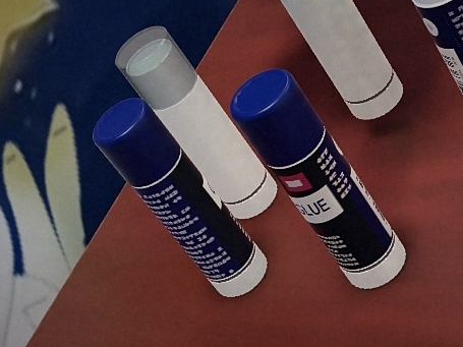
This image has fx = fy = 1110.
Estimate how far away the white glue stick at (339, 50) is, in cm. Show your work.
True span ≈ 2.4 cm
Opposite edges: (320, 63), (370, 31)
Span in the image = √((370 - 320)² + (63 - 31)²) = 59 px
Distance = focal length · true span / span in the image = 1110 · 2.4 / 59 = 45.2 cm
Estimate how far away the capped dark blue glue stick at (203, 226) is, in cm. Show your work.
True span ≈ 2.4 cm
Opposite edges: (180, 245), (228, 208)
Span in the image = √((228 - 180)² + (245 - 208)²) = 61 px
Distance = focal length · true span / span in the image = 1110 · 2.4 / 61 = 43.7 cm
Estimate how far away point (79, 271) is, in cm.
54.0
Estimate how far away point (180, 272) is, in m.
0.497
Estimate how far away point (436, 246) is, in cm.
42.4
